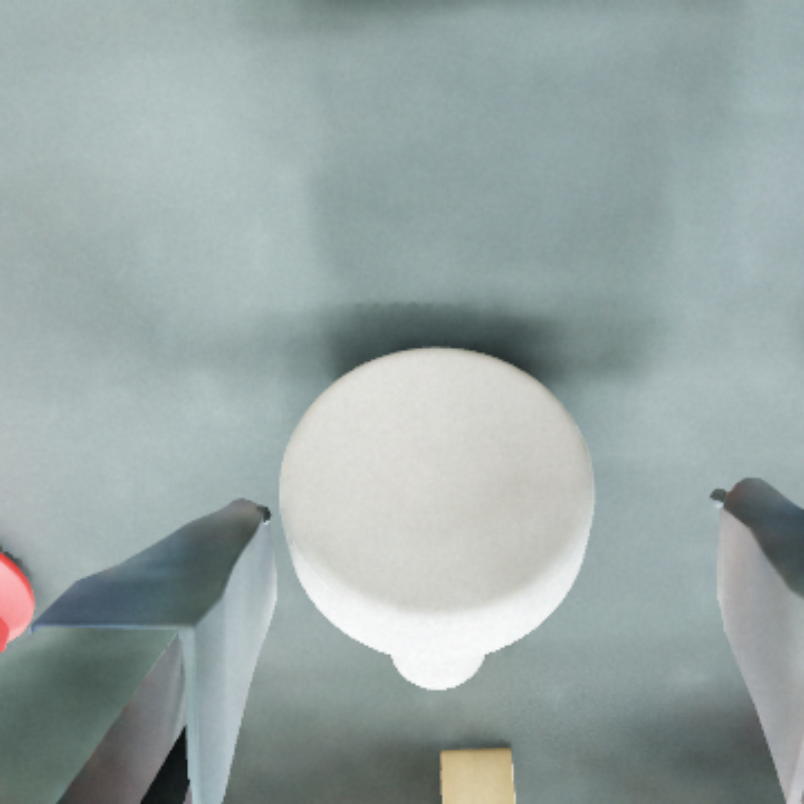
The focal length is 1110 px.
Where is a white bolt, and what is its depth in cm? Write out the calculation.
Pixel: (490, 499)
Endpoints: (324, 616), (549, 391)
Span in pixels = sqrt((549 - 324)^2 + (616 - 391)^2) = 318 px
True span ≈ 3.4 cm
Distance = focal length * true span / span in pixels = 1110 * 3.4 / 318 = 11.9 cm
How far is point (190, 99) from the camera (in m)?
0.105
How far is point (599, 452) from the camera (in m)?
0.144
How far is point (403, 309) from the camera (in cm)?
12.5
